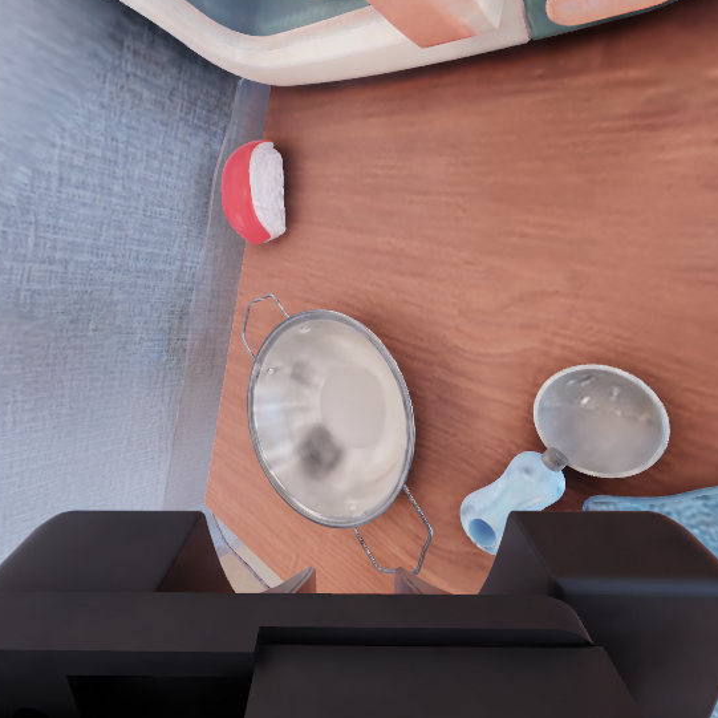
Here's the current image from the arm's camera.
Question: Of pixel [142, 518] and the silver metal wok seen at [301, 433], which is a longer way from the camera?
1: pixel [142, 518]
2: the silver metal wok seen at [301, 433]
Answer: 2

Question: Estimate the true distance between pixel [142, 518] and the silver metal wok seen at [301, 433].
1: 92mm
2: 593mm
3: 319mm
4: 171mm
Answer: 4

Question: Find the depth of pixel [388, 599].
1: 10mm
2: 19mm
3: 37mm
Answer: 3

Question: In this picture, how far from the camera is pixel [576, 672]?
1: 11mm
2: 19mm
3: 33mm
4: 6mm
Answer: 3

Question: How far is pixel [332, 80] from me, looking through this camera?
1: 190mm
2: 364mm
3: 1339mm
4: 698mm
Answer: 1

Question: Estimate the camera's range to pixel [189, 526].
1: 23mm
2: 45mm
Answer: 2

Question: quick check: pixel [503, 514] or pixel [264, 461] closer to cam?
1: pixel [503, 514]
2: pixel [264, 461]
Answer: 1

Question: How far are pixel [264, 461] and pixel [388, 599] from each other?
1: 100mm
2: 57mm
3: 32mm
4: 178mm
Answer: 4

